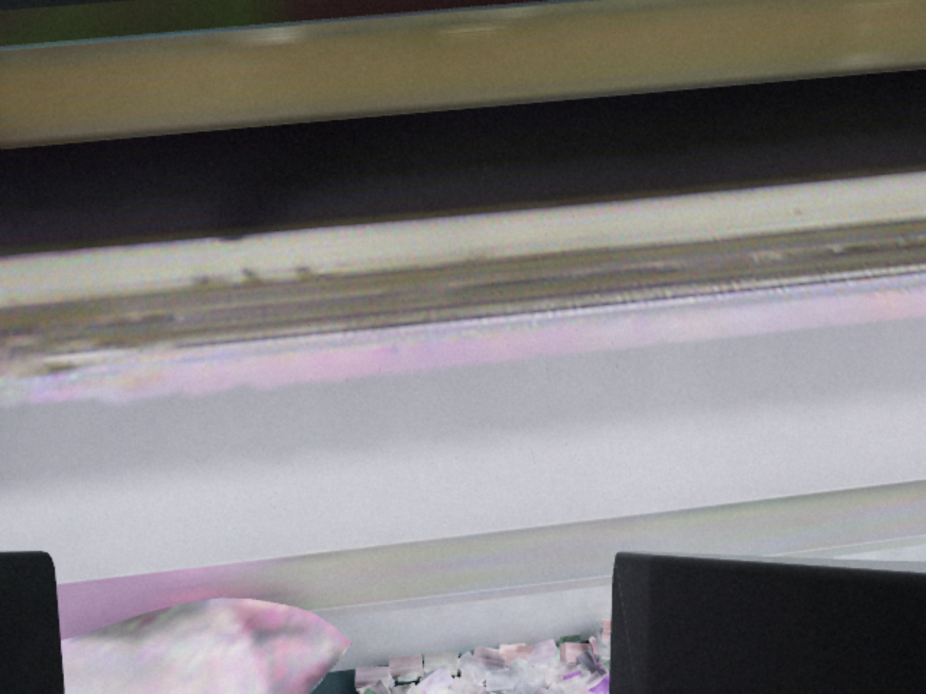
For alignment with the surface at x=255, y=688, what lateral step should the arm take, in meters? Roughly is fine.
0.04 meters left
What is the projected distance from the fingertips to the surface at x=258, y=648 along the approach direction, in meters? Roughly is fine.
0.14 meters
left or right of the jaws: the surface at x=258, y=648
left
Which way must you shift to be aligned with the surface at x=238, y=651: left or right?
left
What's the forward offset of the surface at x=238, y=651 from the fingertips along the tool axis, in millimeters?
143 millimeters
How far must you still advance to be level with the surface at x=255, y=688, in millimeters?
141 millimeters
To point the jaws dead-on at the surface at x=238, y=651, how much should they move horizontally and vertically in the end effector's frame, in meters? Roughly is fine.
0.04 meters left and 0.08 meters down
